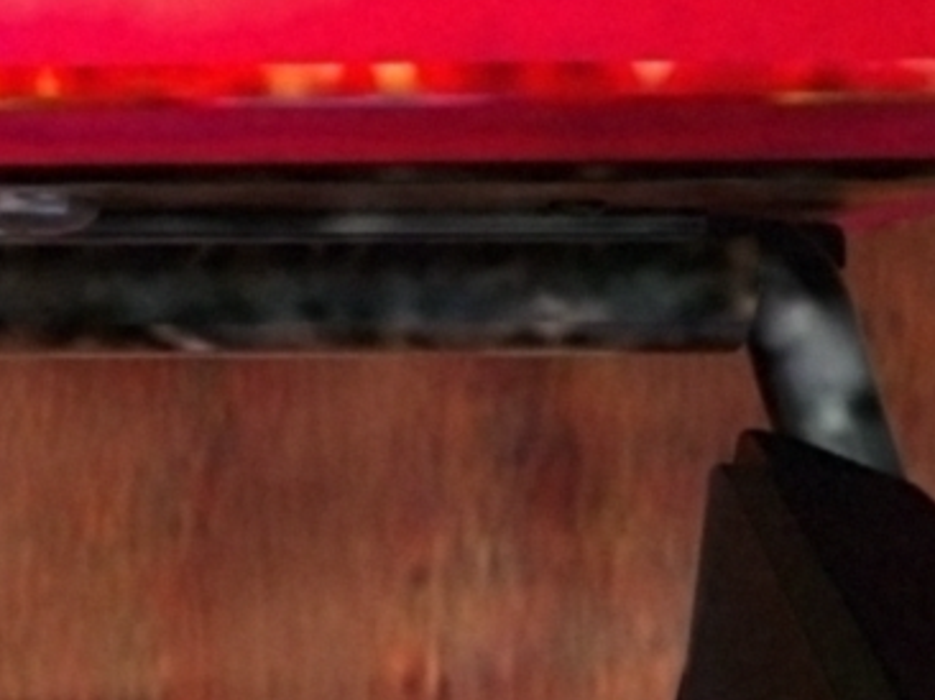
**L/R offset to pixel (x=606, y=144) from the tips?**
2 cm right

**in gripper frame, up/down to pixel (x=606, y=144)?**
3 cm up

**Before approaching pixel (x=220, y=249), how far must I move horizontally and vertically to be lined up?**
0 cm left; 1 cm up

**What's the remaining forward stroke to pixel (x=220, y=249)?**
approx. 3 cm

